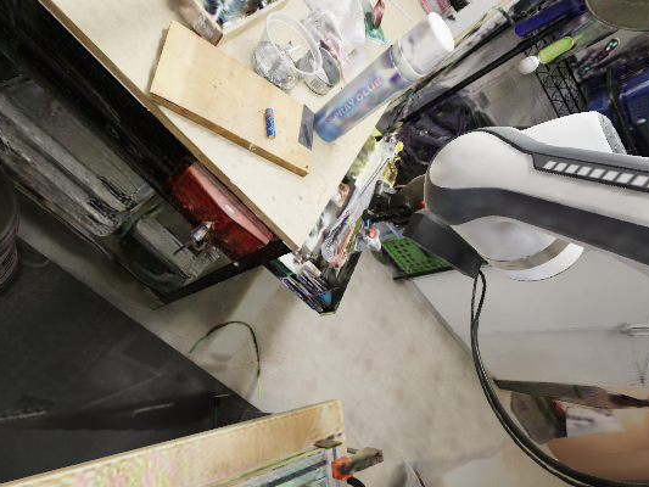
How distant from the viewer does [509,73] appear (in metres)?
1.595

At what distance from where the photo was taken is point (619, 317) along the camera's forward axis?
1.740 m

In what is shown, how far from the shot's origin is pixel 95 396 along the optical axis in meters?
0.991

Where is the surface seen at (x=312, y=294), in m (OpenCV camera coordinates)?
(-0.030, 0.113, 0.730)

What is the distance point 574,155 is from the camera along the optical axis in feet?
0.786

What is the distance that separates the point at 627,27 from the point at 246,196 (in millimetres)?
1152

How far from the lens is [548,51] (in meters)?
1.007

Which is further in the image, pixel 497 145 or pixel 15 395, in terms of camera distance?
pixel 15 395

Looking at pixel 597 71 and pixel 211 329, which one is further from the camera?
pixel 597 71

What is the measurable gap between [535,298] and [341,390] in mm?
1181

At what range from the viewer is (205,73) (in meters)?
0.468

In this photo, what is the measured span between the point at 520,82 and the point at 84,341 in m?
2.095

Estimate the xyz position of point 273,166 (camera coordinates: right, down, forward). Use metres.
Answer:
(-0.086, -0.127, 0.535)

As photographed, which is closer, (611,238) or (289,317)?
(611,238)

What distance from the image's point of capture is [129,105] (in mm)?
469

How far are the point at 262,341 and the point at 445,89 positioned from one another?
1351 mm

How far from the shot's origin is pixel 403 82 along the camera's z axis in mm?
515
